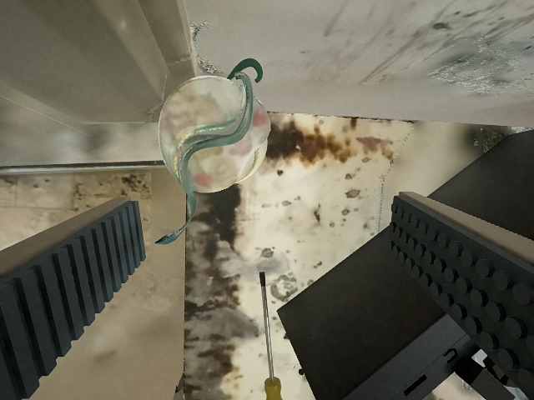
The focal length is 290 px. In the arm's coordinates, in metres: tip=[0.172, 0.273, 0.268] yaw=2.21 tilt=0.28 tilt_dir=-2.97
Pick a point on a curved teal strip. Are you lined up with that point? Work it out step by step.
Curved teal strip: pixel (167, 240)
Spot straight below the gripper: (237, 201)
Error right in the image ≈ -0.066 m
Error up in the image ≈ -0.032 m
Image right, in the arm's axes = (cos(yaw), sin(yaw)) = (cos(2.21), sin(2.21)) = (-0.597, 0.803)
Image up, in the arm's axes = (-sin(yaw), cos(yaw)) = (-0.803, -0.597)
Move = error right × image right + error up × image up = -0.066 × (-0.597, 0.803) + (-0.032) × (-0.803, -0.597) = (0.065, -0.034) m
Goal = tip + move = (0.172, 0.273) + (0.065, -0.034) = (0.237, 0.239) m
Length of the move = √(0.065² + (-0.034)²) = 0.073 m
Lined up (within 0.02 m)? 0.073 ≥ 0.02, so no
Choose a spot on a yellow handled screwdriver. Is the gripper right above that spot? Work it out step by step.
Yellow handled screwdriver: pixel (271, 394)
Spot straight below the gripper: (237, 201)
Error right in the image ≈ 0.033 m
Error up in the image ≈ -0.225 m
Image right, in the arm's axes = (cos(yaw), sin(yaw)) = (cos(2.21), sin(2.21)) = (-0.597, 0.803)
Image up, in the arm's axes = (-sin(yaw), cos(yaw)) = (-0.803, -0.597)
Move = error right × image right + error up × image up = 0.033 × (-0.597, 0.803) + (-0.225) × (-0.803, -0.597) = (0.161, 0.161) m
Goal = tip + move = (0.172, 0.273) + (0.161, 0.161) = (0.333, 0.434) m
Length of the move = √(0.161² + 0.161²) = 0.228 m
Lined up (within 0.02 m)? 0.228 ≥ 0.02, so no
